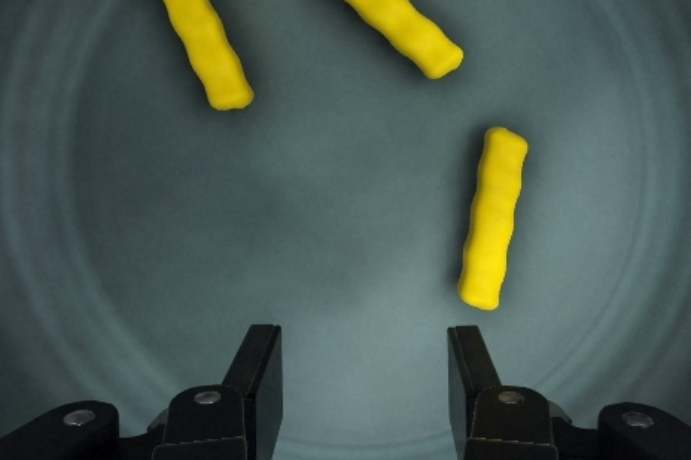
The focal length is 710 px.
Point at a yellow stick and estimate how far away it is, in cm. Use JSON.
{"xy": [505, 171], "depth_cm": 20.4}
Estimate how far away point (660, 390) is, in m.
0.211
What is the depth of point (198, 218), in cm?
21.9
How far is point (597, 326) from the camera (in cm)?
22.0
